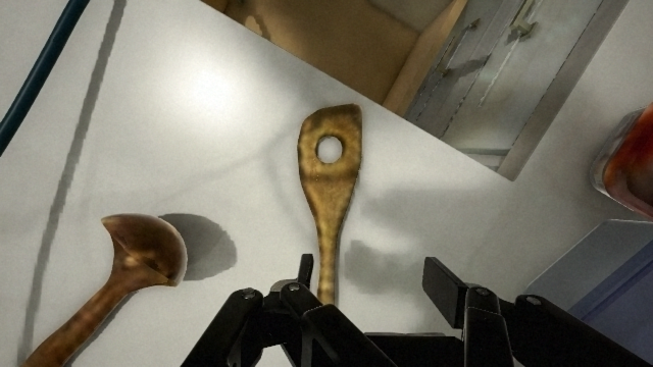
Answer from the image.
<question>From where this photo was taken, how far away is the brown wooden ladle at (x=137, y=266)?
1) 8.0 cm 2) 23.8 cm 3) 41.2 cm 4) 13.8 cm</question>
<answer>2</answer>
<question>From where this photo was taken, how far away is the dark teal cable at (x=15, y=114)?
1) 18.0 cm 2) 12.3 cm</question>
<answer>1</answer>
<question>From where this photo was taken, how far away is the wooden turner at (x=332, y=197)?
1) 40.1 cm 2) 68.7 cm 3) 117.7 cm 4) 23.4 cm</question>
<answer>4</answer>
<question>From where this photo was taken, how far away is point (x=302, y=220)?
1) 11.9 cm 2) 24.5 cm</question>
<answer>2</answer>
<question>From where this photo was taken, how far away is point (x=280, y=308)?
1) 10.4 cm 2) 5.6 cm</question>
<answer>1</answer>
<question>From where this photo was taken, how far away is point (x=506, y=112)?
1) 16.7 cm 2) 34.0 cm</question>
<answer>2</answer>
